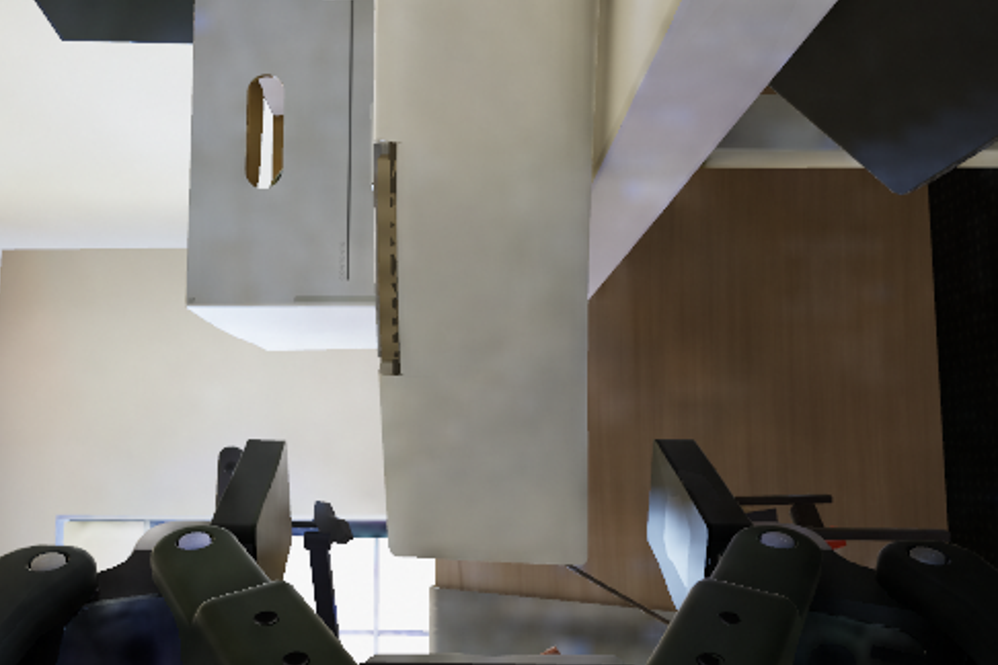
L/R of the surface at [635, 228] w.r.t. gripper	right
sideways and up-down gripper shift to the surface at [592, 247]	right by 33 millimetres; up by 33 millimetres
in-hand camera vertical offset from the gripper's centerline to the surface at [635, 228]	up by 41 millimetres
